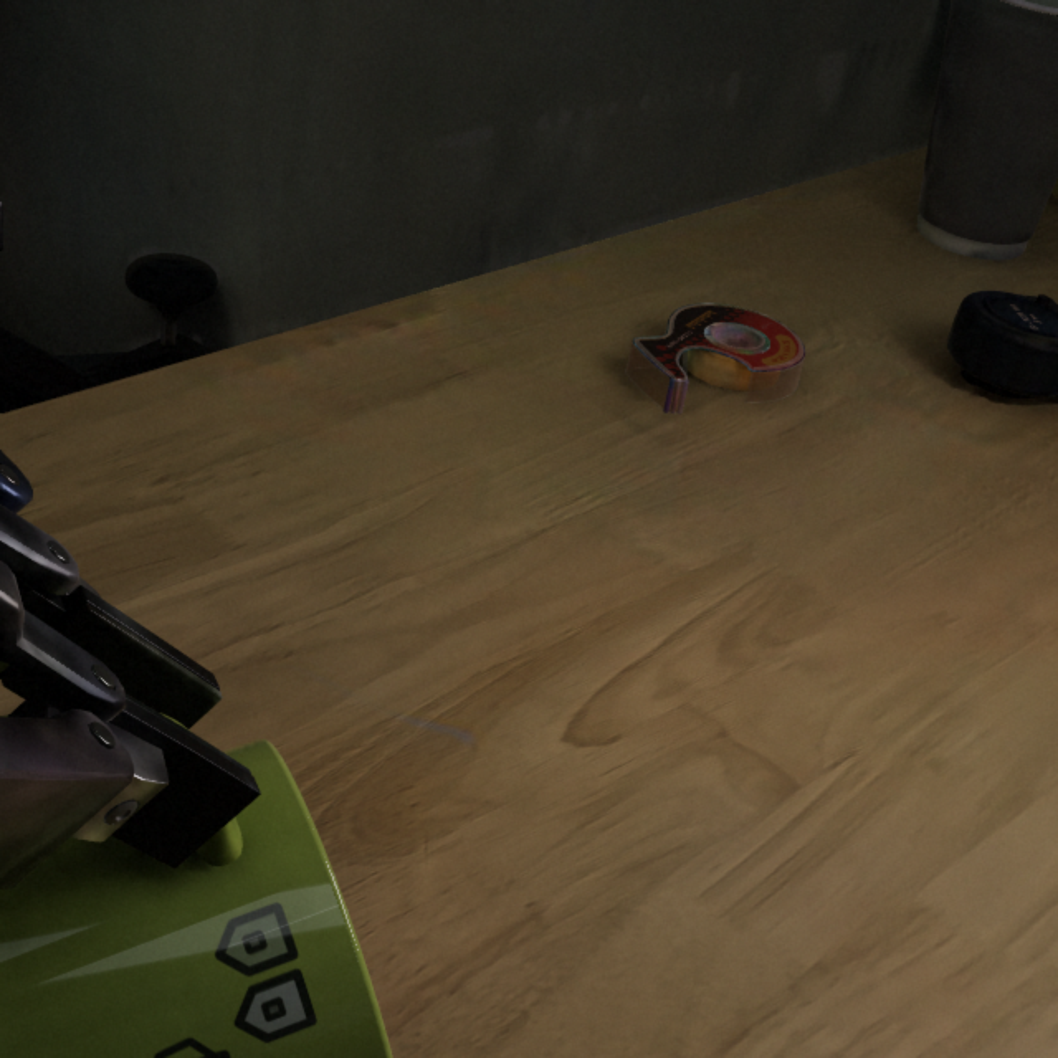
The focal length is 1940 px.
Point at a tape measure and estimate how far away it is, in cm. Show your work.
Pixel: (994, 359)
Edge pixels: (1002, 290), (1002, 396)
Apparent size = 396 - 290 = 106 px
Physical size ≈ 5.1 cm
Distance = focal length × physical size / apparent size = 1940 × 5.1 / 106 = 93.3 cm
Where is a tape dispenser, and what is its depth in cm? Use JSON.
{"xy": [759, 343], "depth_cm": 85.5}
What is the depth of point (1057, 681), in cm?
68.8
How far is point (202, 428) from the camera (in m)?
0.747
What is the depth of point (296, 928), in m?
0.353
